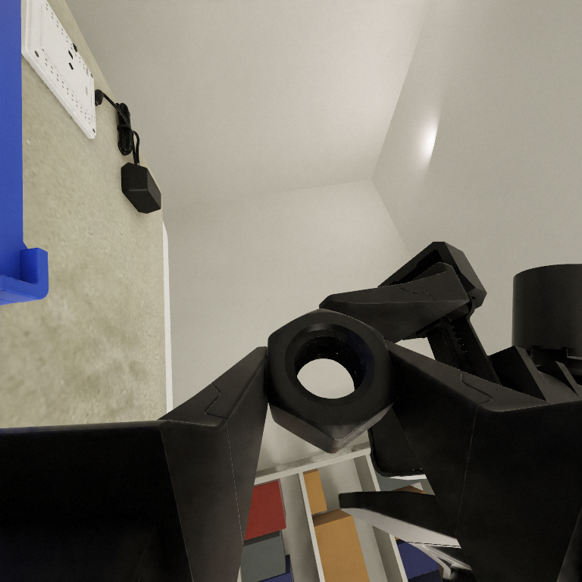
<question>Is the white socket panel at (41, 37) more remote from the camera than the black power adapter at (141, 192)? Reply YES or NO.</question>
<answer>NO.</answer>
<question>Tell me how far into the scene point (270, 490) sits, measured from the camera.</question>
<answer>1.63 meters.</answer>
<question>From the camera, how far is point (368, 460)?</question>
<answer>1.68 meters.</answer>
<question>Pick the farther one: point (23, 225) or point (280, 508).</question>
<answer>Point (280, 508).</answer>
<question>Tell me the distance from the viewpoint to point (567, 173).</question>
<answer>1.40 meters.</answer>
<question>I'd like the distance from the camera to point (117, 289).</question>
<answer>0.29 meters.</answer>
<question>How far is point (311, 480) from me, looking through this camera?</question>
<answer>1.70 meters.</answer>
